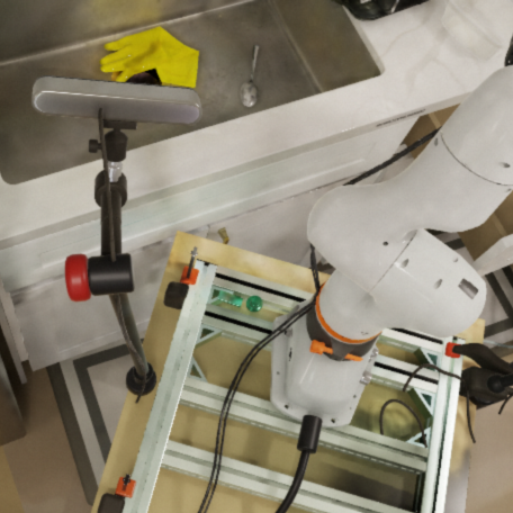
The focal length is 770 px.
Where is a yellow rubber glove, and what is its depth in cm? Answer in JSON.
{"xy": [154, 55], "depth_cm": 163.0}
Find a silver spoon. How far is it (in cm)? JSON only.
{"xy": [249, 97], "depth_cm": 161.5}
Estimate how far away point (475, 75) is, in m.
1.422
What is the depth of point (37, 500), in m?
1.930
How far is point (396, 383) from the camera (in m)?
1.342
